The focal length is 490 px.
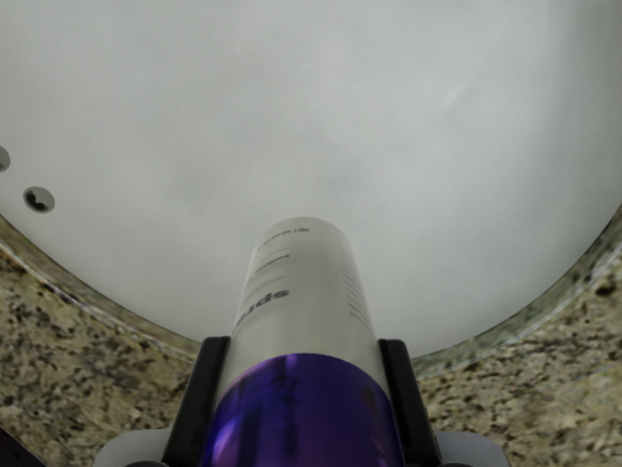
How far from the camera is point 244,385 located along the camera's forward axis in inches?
3.52

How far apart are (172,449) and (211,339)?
31 mm

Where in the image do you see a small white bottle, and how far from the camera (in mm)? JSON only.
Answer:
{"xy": [308, 291], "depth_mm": 115}

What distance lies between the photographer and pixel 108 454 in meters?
0.086

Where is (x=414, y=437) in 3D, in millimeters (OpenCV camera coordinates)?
(18, 36, 86)

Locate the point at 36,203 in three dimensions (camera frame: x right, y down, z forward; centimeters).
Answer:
(-15.4, -1.6, 27.6)

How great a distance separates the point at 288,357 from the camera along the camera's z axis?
9.2cm

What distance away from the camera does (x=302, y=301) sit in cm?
11.1

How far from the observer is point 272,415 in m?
0.078

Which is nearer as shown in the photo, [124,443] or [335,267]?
[124,443]

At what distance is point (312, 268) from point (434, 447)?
0.180 ft

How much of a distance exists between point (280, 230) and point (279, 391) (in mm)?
80

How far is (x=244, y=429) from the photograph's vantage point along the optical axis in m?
0.078

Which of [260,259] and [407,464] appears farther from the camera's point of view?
[260,259]

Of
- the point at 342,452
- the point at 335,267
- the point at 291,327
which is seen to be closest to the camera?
the point at 342,452

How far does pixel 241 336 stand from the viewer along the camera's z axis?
0.108m

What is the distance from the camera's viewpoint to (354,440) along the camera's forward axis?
0.075m
